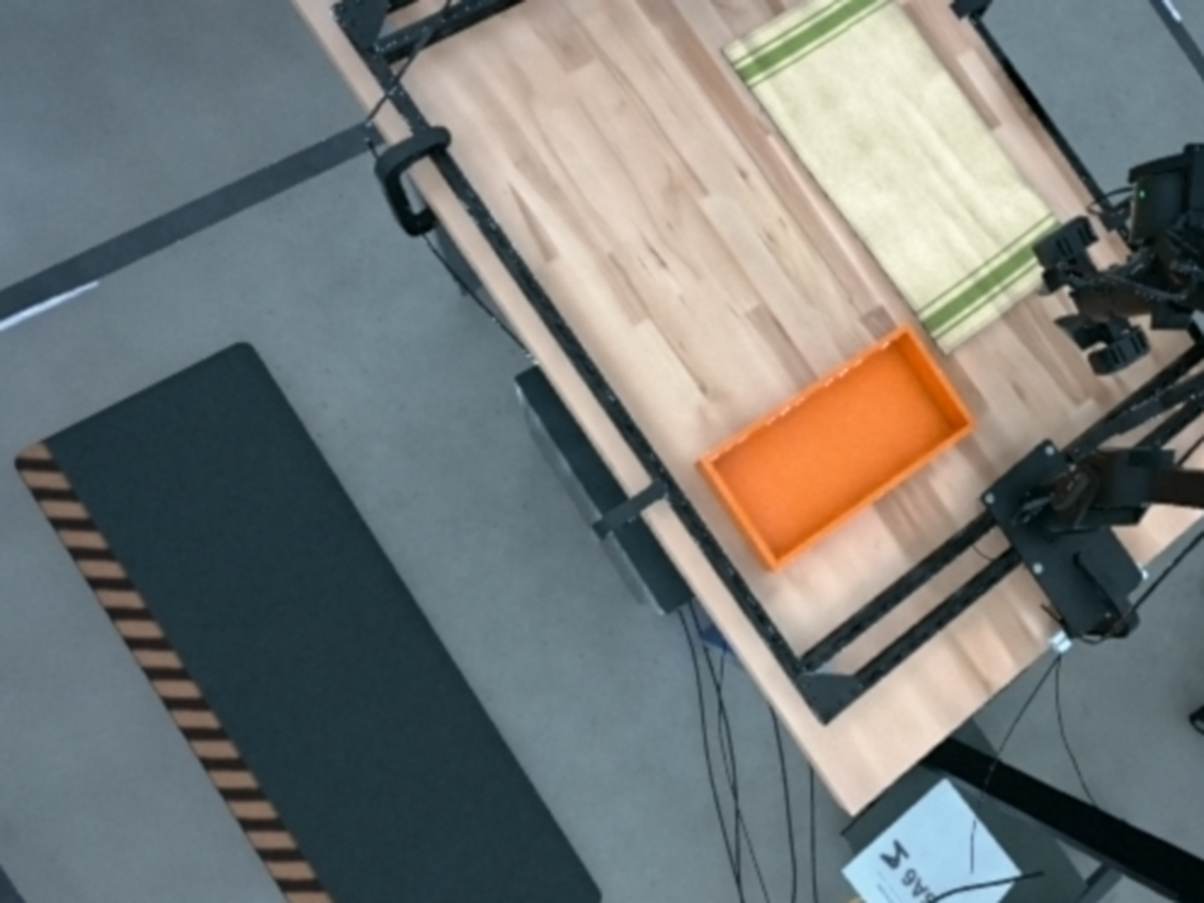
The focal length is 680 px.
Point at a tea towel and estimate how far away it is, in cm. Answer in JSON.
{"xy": [923, 137], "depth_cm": 90.5}
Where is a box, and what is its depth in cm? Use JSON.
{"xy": [865, 428], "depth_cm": 83.8}
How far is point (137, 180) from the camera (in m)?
1.52
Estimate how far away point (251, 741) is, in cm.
141.0
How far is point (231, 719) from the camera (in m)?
1.41
